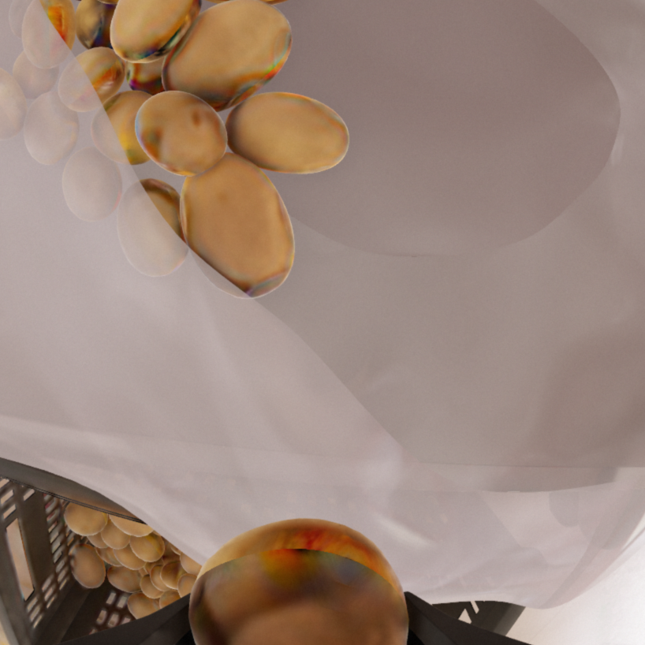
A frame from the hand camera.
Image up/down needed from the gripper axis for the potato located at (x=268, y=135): up
